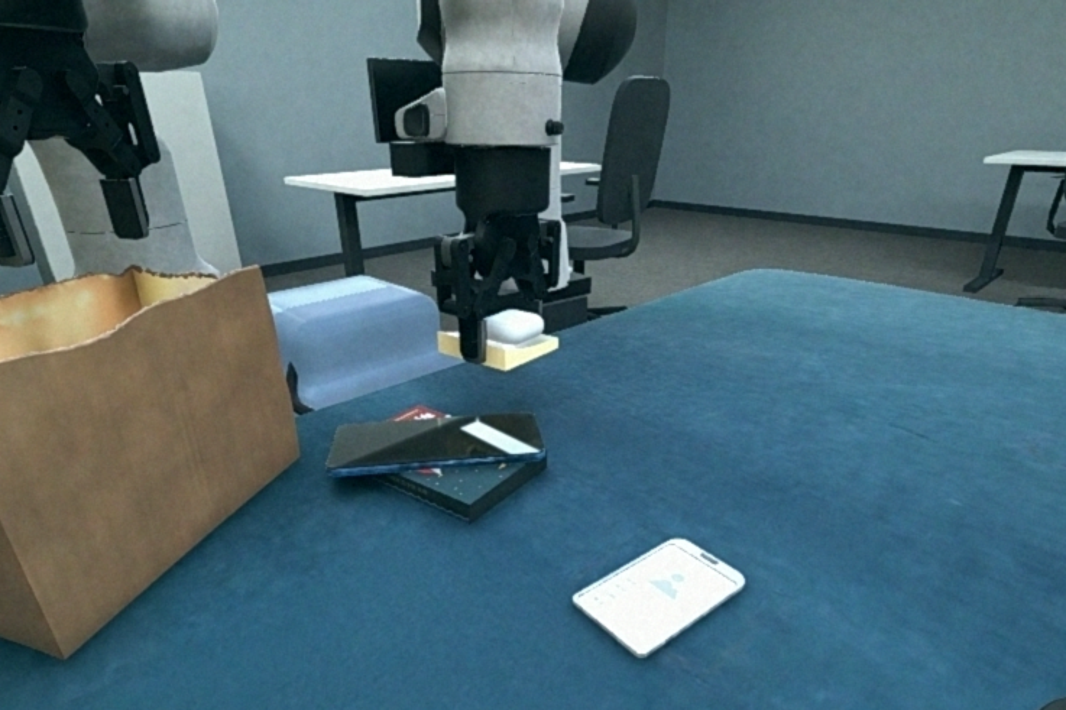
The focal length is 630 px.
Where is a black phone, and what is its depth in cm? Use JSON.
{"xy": [443, 441], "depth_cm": 49.4}
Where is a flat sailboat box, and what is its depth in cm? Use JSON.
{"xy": [427, 486], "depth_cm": 45.2}
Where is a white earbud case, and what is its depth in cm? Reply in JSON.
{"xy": [502, 326], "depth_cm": 53.2}
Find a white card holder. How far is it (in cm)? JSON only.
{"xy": [693, 584], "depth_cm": 37.8}
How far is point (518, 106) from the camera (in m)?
0.44
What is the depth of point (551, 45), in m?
0.44
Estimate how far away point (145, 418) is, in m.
0.37
